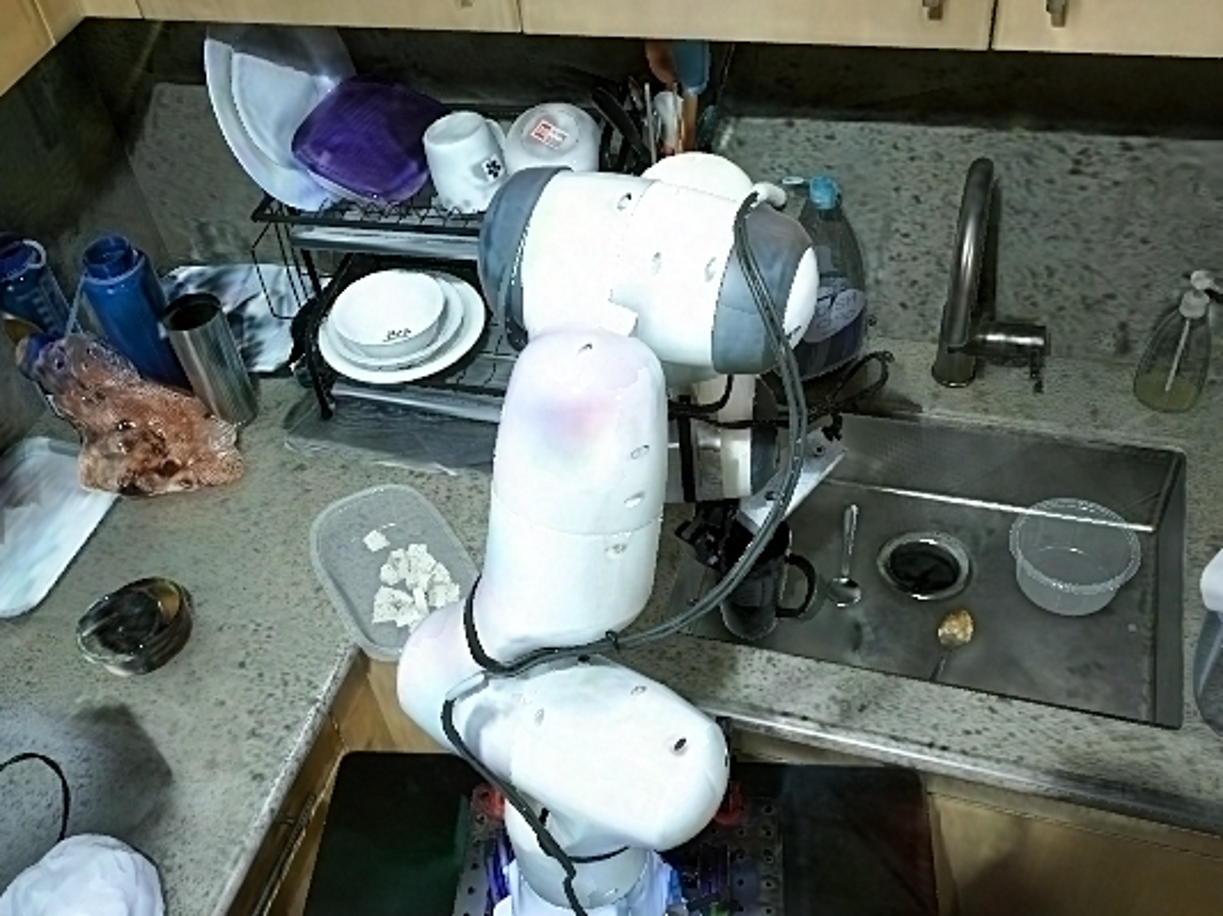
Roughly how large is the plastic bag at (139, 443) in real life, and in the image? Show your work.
True size ≈ 25.5 cm
Opposite edges: (39, 374), (204, 488)
Size in pixels = √((204 - 39)² + (488 - 374)²) = 201 px
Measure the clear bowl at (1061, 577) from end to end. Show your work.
True size ≈ 14.1 cm
Opposite edges: (1075, 498), (1075, 614)
Size in pixels = 614 - 498 = 116 px
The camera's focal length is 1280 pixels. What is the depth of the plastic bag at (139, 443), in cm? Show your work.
Depth = focal length · true size / size in pixels = 1280 · 25.5 / 201 = 162.4 cm
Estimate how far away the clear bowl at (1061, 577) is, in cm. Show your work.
Depth = focal length · true size / size in pixels = 1280 · 14.1 / 116 = 155.6 cm
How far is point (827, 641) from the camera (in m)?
1.543
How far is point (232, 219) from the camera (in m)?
1.927
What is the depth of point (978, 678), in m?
1.476
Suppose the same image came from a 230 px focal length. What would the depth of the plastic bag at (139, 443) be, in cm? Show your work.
Depth = focal length · true size / size in pixels = 230 · 25.5 / 201 = 29.2 cm
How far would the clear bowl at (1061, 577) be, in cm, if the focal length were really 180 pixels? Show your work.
Depth = focal length · true size / size in pixels = 180 · 14.1 / 116 = 21.9 cm
